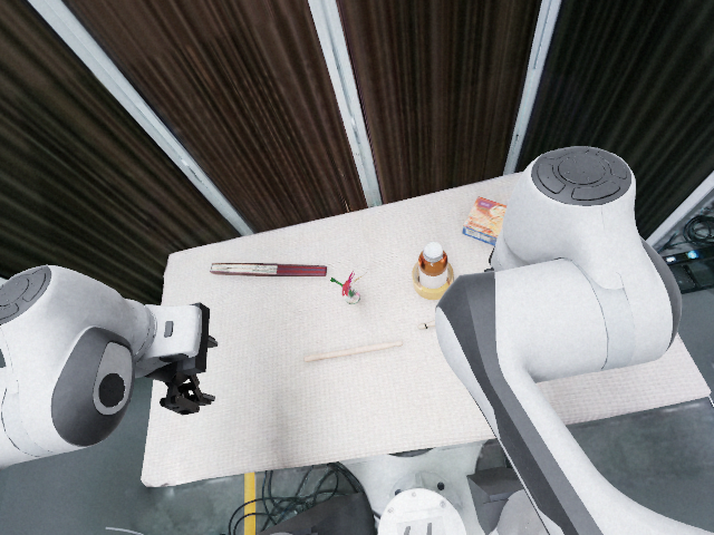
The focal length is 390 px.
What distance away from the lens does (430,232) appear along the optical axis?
100.6 cm

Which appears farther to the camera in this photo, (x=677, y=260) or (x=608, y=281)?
(x=677, y=260)

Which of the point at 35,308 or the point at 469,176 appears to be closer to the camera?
the point at 35,308

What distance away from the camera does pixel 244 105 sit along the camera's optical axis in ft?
2.958

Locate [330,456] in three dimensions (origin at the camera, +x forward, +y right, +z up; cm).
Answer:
(82.4, -5.6, -40.3)

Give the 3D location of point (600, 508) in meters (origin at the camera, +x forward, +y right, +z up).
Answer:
(0.199, 0.125, -0.124)

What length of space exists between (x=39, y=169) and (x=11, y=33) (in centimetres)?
28.1

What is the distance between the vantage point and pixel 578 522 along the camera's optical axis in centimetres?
19.8

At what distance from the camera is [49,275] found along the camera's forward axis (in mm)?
370

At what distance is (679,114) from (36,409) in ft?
4.189

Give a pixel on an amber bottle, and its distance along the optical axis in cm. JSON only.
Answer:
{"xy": [438, 273], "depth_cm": 82.8}

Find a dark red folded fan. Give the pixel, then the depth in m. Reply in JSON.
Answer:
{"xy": [242, 269], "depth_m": 1.042}

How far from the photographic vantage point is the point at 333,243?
104.7 centimetres

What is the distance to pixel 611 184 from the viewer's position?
0.281 meters

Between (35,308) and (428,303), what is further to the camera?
(428,303)

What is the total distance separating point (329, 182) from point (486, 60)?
523 millimetres

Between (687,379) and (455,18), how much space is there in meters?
0.886

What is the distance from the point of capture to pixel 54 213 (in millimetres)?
923

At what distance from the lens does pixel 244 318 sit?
1002mm
